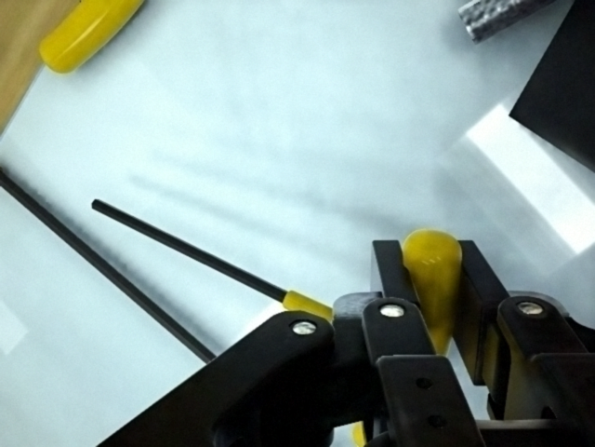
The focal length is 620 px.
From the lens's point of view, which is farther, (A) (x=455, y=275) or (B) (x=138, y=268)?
(B) (x=138, y=268)

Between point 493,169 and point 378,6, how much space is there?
0.059m

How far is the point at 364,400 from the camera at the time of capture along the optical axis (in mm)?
125

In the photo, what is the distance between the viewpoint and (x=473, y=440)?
0.084 meters

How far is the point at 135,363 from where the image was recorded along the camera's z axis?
254 millimetres

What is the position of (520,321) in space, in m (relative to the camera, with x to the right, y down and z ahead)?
(0.043, 0.019, 0.120)

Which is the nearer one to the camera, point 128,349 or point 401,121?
point 401,121

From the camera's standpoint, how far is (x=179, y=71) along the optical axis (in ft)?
0.698

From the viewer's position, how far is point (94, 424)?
0.271 m

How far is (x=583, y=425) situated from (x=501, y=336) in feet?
0.130

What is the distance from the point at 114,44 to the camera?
219 millimetres

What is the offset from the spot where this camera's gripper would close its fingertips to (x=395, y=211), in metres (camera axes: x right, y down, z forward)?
(-0.002, -0.017, 0.028)

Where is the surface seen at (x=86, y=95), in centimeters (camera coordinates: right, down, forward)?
(-7.7, -4.7, 22.9)

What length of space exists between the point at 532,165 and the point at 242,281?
0.092 metres

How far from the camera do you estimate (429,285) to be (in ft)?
0.486

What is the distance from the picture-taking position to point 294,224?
0.213 metres

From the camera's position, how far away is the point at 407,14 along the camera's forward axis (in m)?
0.182

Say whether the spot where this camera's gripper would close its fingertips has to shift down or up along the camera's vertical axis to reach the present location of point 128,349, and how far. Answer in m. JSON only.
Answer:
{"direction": "down", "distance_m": 0.038}

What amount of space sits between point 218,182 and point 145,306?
5.7 cm

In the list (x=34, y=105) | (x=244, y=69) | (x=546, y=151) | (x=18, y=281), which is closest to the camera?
(x=546, y=151)

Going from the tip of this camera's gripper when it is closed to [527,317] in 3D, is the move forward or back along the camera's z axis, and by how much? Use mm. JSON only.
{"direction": "back", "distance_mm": 50}

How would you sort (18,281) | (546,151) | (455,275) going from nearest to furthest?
(455,275) < (546,151) < (18,281)

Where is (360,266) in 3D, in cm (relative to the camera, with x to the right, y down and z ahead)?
(2.1, 1.4, 20.8)

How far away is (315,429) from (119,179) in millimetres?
142

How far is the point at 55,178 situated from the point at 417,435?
0.653ft

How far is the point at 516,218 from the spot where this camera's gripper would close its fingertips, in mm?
39

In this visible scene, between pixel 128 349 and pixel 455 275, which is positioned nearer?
pixel 455 275
